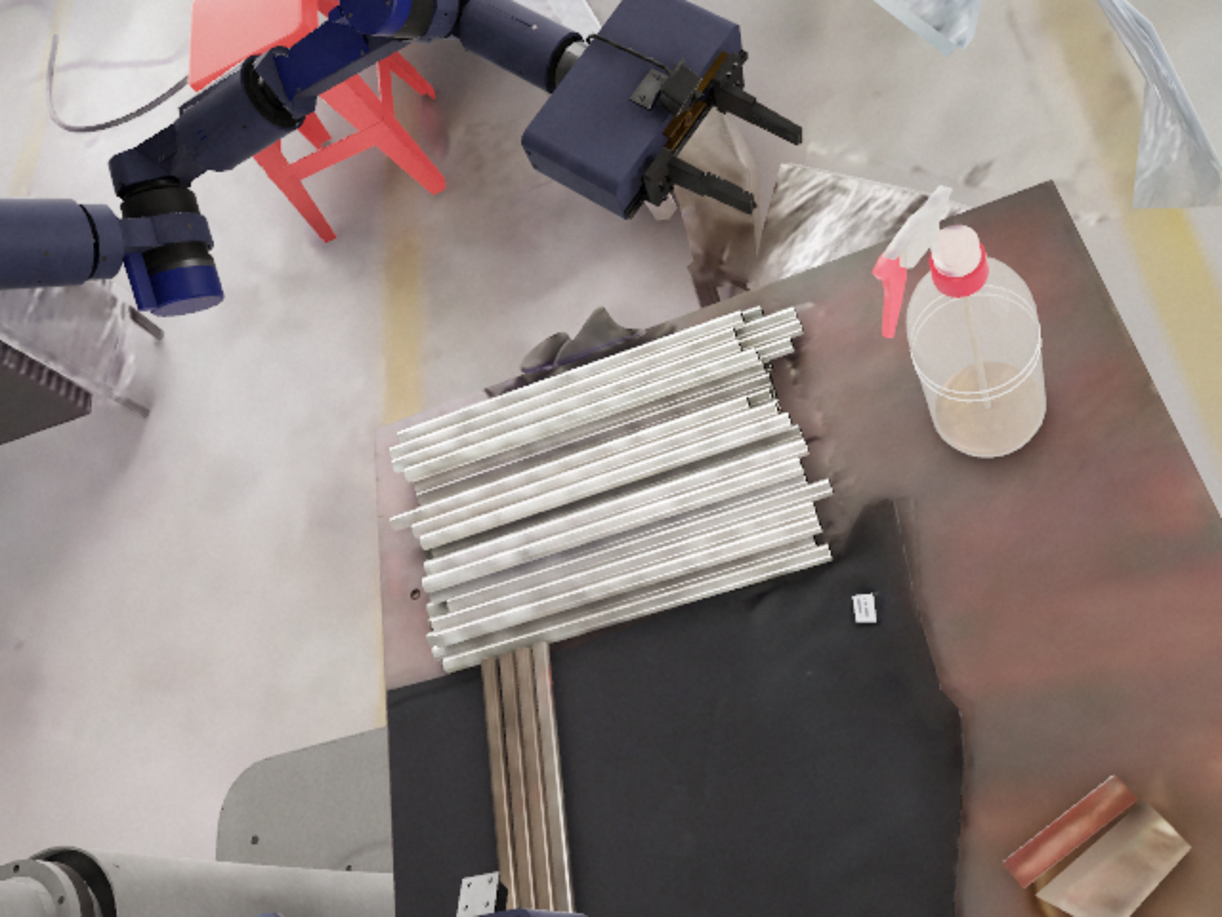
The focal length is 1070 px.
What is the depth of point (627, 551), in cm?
90.8
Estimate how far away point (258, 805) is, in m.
1.433
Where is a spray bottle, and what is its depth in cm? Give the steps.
Pixel: (984, 331)
Opposite edges: (910, 346), (1040, 335)
Size in the image = √((1040 - 910)² + (346 - 335)²) = 130 px
Real size ≈ 8.5 cm
Depth = focal length · real size / size in the image = 1070 · 8.5 / 130 = 70.0 cm
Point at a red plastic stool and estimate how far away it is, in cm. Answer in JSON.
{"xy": [421, 169], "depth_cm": 219.0}
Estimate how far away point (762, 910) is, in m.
0.774
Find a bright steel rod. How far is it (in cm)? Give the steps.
Pixel: (541, 547)
Opposite edges: (423, 586), (801, 464)
Size in the image = √((801 - 423)² + (586 - 464)²) = 397 px
Real size ≈ 35.1 cm
Depth = focal length · real size / size in the image = 1070 · 35.1 / 397 = 94.6 cm
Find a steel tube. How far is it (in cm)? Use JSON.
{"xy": [545, 858], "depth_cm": 83.9}
